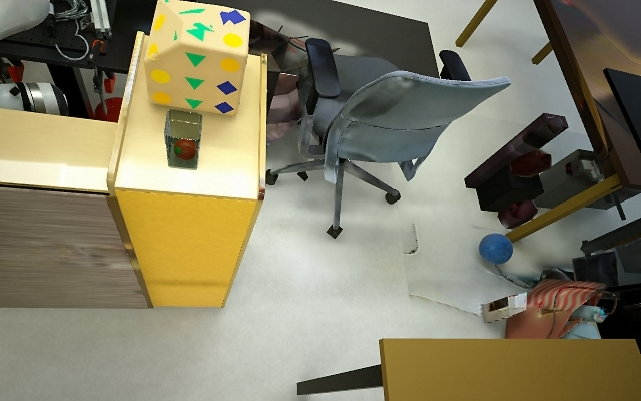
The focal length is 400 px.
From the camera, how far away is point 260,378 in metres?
1.581

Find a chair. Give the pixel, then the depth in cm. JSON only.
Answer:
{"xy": [401, 122], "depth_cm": 134.1}

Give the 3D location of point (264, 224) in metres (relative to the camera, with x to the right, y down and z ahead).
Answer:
(-0.258, 0.109, 1.874)

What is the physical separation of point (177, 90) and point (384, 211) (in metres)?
1.470

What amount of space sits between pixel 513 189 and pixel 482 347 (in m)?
1.393

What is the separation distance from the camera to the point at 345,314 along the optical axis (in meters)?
1.792

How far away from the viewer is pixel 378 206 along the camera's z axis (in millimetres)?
2099

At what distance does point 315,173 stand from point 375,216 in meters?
0.372

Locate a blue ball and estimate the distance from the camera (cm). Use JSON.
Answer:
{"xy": [500, 254], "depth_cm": 201.0}

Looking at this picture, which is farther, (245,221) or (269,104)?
(269,104)

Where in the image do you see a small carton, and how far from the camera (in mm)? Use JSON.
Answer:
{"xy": [490, 314], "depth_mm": 1940}

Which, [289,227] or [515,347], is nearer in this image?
[515,347]

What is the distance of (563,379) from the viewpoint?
2.964ft

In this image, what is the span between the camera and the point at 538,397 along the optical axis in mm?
867

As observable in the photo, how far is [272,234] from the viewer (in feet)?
6.112

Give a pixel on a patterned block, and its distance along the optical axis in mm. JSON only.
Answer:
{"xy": [213, 50], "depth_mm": 701}

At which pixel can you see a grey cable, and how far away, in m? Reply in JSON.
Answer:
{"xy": [70, 14], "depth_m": 1.185}

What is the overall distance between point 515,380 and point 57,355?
1470 millimetres

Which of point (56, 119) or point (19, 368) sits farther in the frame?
point (19, 368)

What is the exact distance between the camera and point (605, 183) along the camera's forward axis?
67.26 inches

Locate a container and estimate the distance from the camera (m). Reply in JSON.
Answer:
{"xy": [186, 151], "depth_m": 0.723}

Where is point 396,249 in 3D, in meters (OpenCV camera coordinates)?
(0.378, 0.243, 2.015)

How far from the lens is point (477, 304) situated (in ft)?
6.587
